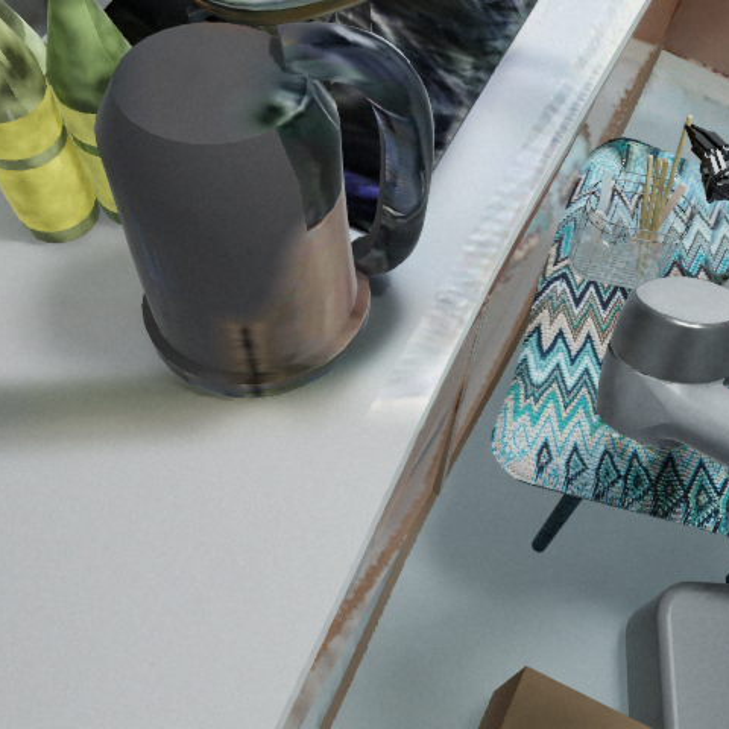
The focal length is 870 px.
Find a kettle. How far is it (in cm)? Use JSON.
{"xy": [199, 163], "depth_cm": 56.1}
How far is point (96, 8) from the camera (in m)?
0.67
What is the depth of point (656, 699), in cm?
131.2
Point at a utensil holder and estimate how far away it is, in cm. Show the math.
Location: (640, 268)
Endpoints: (584, 207), (669, 259)
Span in pixels = √((669 − 584)² + (259 − 207)²) = 100 px
Real span ≈ 14.2 cm
Distance = focal length × real span ÷ span in pixels = 870 × 14.2 ÷ 100 = 123.5 cm
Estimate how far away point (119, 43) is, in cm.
69.4
